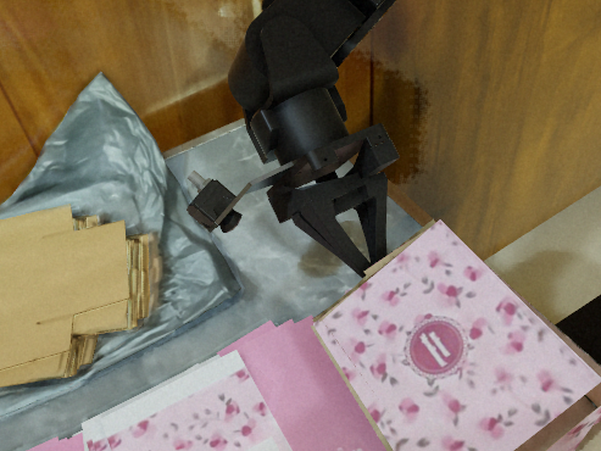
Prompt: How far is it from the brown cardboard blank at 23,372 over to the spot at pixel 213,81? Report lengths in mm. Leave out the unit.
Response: 391

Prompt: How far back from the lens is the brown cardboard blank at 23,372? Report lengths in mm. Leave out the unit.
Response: 471

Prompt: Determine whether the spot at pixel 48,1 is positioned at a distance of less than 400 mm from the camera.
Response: No

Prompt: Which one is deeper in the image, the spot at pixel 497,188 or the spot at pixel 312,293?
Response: spot at pixel 497,188

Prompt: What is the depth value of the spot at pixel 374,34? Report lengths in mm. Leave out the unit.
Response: 811

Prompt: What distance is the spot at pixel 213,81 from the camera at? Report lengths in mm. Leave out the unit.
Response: 707

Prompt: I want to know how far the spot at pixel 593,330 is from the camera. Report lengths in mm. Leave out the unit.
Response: 1017

